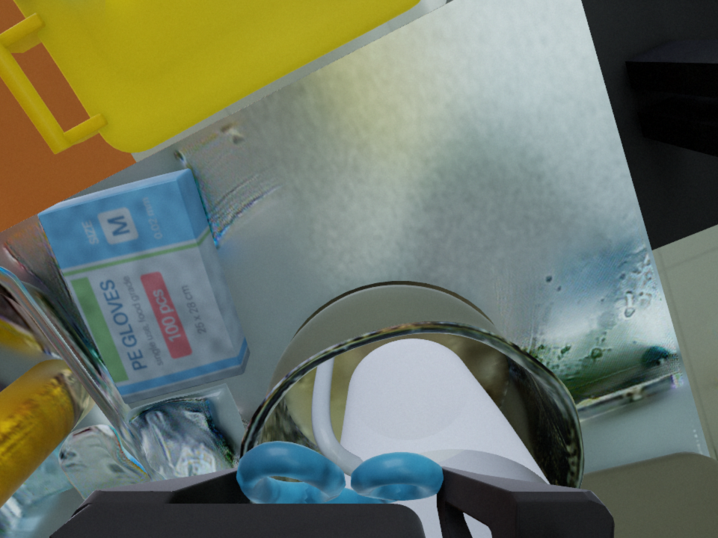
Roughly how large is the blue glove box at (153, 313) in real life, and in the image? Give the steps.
Real span ≈ 16.9 cm
Edges: (112, 187), (178, 390)
Span in pixels = √((178 − 112)² + (390 − 187)²) = 213 px
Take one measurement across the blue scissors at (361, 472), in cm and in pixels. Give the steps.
Real span ≈ 6.2 cm
Edges: (237, 472), (442, 472)
Span in pixels = 442 − 237 = 205 px
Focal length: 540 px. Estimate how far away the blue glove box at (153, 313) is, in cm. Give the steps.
Distance from the camera = focal length × real span ÷ span in pixels = 540 × 16.9 ÷ 213 = 42.8 cm
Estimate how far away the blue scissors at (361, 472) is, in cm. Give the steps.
Distance from the camera = focal length × real span ÷ span in pixels = 540 × 6.2 ÷ 205 = 16.3 cm
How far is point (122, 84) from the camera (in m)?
0.582
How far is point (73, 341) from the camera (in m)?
0.443
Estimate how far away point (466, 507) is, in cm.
14.6
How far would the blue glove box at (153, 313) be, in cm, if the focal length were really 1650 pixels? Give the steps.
Distance from the camera = focal length × real span ÷ span in pixels = 1650 × 16.9 ÷ 213 = 130.9 cm
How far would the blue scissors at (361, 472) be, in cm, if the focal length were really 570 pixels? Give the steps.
Distance from the camera = focal length × real span ÷ span in pixels = 570 × 6.2 ÷ 205 = 17.2 cm
